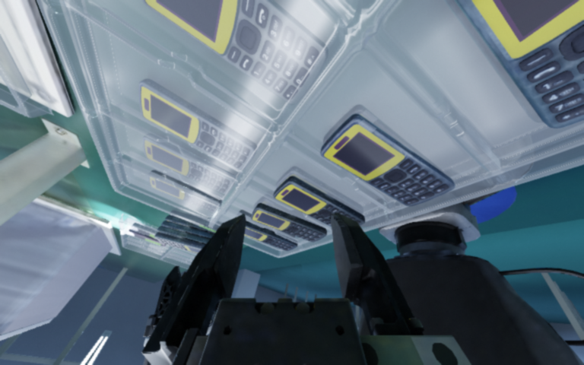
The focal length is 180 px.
Should the jaws be shifted right to match up with the metal upright post at <49, 153>? Write 1 for yes and 0 for no. -> 0
Should the jaws be shifted right to match up with the white work board at <38, 43>? Write 1 for yes and 0 for no. -> 0
Should the jaws be shifted right to match up with the phone at <381, 164>? Write 1 for yes and 0 for no. -> 1
Should the jaws be shifted right to match up with the spot at pixel <268, 207>? Write 1 for yes and 0 for no. -> 0
Should the jaws be shifted right to match up with the spot at pixel <3, 214>? Write 1 for yes and 0 for no. -> 0
Should the jaws be shifted right to match up with the spot at pixel <39, 176>? Write 1 for yes and 0 for no. -> 0
how far is the phone at <381, 164> in front of gripper along the direction its pointing
I need it in cm. Round it. Leave out the unit. -> 5
